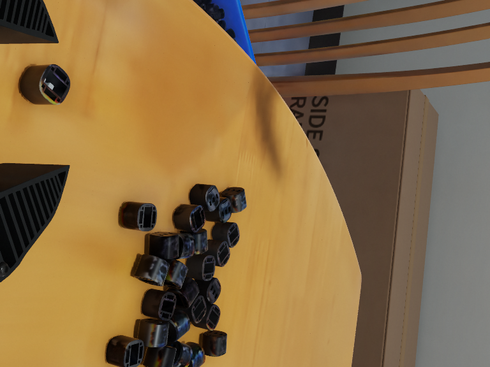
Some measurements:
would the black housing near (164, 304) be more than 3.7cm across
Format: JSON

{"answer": false}

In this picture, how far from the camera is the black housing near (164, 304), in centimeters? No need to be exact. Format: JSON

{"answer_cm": 32}

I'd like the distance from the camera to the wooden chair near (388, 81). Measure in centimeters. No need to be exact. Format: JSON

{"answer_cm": 100}

